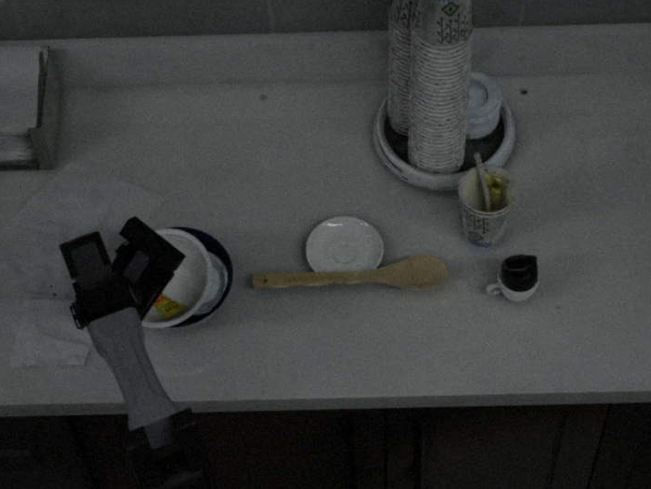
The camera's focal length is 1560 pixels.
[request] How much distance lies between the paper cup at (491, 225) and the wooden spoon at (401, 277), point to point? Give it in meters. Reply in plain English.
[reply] Just about 0.16m.
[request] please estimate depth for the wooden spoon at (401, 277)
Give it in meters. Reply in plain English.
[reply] Its depth is about 2.38m.
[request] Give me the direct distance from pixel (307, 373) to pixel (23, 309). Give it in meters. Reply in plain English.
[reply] 0.45m or so.
